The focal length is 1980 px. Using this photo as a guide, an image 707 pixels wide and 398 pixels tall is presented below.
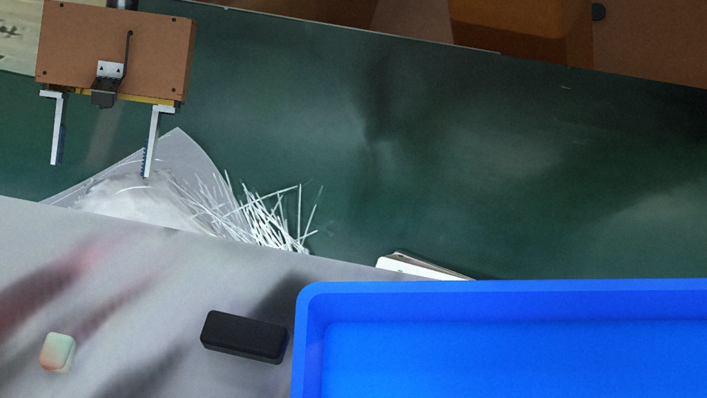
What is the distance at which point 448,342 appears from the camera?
1.617 metres

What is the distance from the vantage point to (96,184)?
7.204 ft

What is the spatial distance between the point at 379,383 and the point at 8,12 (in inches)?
36.31

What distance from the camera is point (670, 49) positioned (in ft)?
9.010

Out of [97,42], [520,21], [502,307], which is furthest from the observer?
[520,21]

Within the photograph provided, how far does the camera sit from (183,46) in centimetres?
207.7

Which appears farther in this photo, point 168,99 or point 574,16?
point 574,16

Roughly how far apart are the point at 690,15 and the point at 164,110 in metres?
0.969

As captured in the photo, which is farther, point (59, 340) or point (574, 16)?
point (574, 16)

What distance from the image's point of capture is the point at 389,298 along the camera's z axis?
160.0 centimetres

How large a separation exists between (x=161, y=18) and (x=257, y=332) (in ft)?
1.829

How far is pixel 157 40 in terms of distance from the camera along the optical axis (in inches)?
81.81

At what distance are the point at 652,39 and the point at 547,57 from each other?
0.481 m

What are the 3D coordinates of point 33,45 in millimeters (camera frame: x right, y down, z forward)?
(-373, -178, 2314)

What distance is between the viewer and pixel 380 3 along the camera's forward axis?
9.318 ft

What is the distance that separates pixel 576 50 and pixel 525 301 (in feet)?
2.784

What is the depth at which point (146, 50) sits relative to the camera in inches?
81.84

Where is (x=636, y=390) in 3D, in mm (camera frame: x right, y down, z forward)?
(225, 152, 1578)

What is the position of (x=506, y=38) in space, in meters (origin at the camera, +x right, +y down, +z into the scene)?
(0.178, -0.187, 2.306)

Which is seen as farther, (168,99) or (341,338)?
(168,99)

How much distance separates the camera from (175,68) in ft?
6.818

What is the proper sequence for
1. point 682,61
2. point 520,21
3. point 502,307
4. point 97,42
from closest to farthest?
point 502,307 < point 97,42 < point 520,21 < point 682,61

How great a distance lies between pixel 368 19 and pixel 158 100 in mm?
1005
